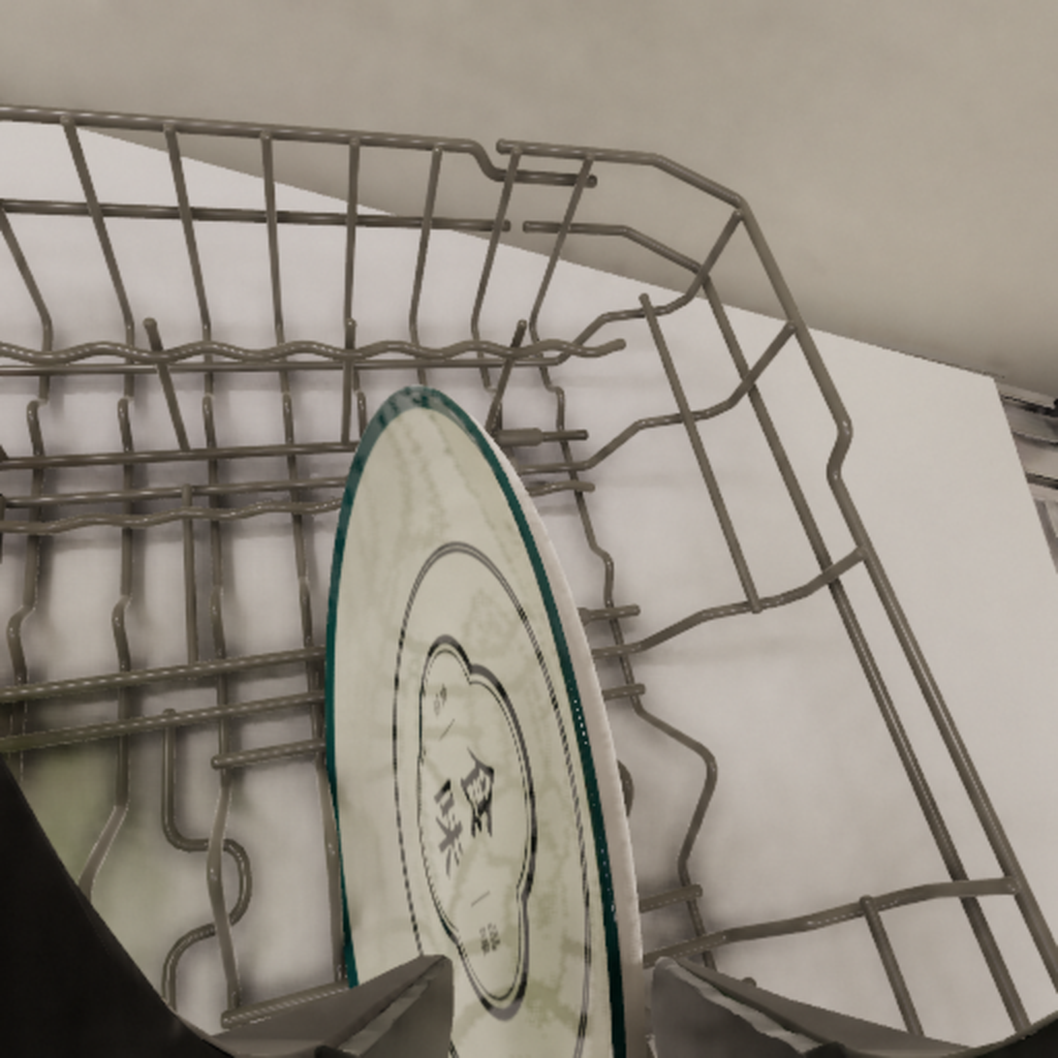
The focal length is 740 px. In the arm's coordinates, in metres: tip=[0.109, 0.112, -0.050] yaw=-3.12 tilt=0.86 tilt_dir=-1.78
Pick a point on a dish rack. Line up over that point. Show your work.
Dish rack: at (972, 889)
Where the gripper would land: (495, 943)
Error right in the picture: about 0.144 m
Error up in the picture: about 0.012 m
Picture right, in the arm's axes = (cos(yaw), sin(yaw)) = (cos(-3.12), sin(-3.12)) = (-1.000, -0.022)
Picture up, in the arm's axes = (-sin(yaw), cos(yaw)) = (0.022, -1.000)
Move = error right * picture right + error up * picture up = 0.144 * (-1.000, -0.022) + 0.012 * (0.022, -1.000) = (-0.144, -0.015) m
New position = tip + move = (0.109, 0.112) + (-0.144, -0.015) = (-0.035, 0.097) m
Length of the move = sqrt((-0.144)^2 + (-0.015)^2) = 0.145 m
Lined up before the move (within 0.02 m)? 0.145 >= 0.02, so no
